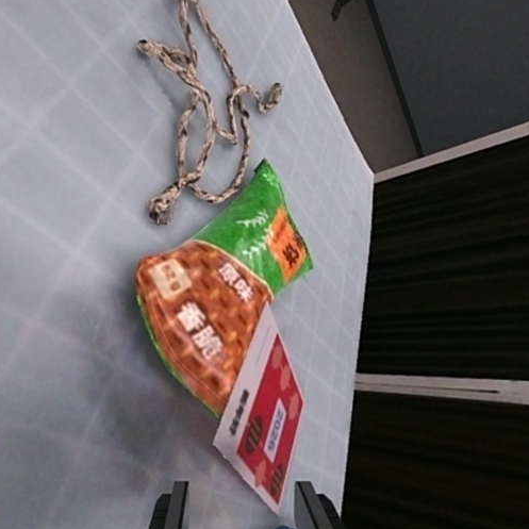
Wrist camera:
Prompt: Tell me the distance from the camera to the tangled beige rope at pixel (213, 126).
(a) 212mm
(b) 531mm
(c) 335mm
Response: (a) 212mm

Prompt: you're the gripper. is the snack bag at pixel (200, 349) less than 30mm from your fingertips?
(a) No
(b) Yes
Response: (a) No

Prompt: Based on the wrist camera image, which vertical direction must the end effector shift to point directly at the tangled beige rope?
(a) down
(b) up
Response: (b) up

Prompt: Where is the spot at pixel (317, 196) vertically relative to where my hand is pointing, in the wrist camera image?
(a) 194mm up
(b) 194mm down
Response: (a) 194mm up

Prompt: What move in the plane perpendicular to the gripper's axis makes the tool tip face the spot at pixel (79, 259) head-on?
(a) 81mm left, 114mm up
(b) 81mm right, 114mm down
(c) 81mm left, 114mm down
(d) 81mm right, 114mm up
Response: (a) 81mm left, 114mm up

